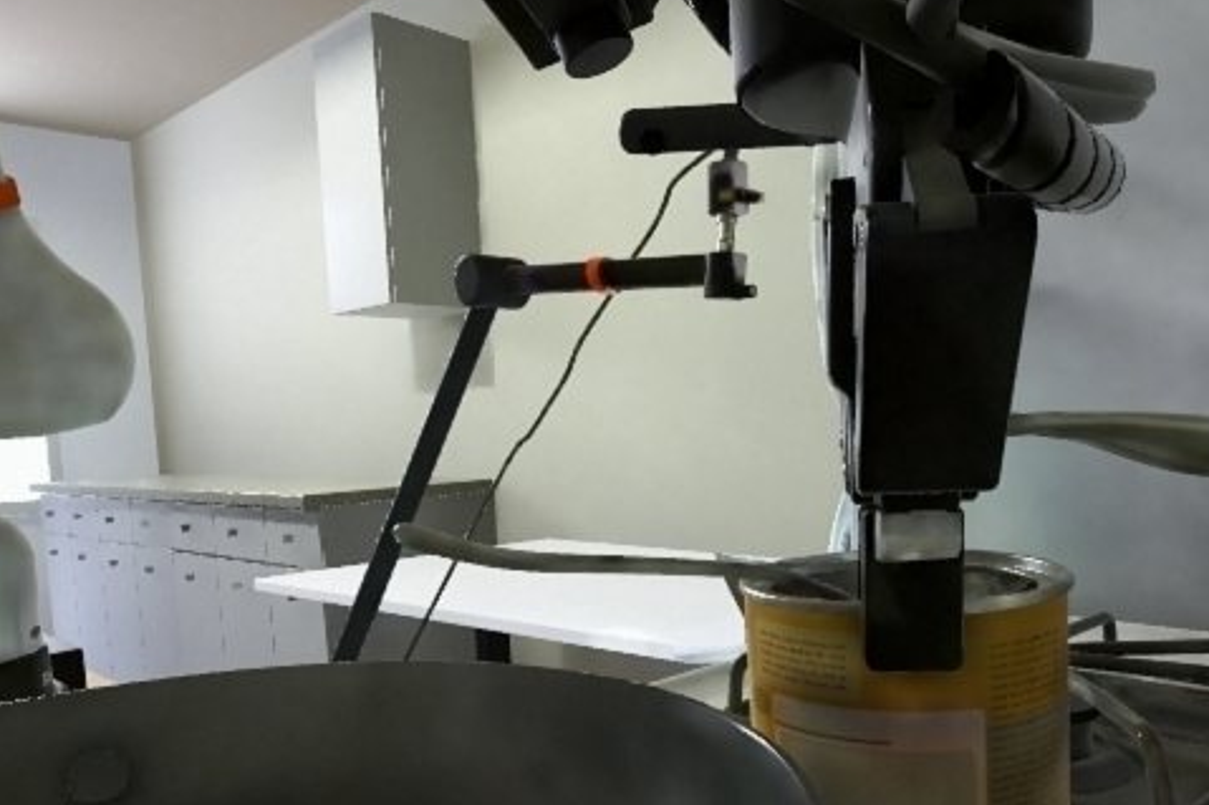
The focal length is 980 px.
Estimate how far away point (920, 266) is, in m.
0.16
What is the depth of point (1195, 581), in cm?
62.3
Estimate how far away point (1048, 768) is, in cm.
23.6
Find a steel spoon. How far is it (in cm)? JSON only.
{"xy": [435, 543], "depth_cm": 22.0}
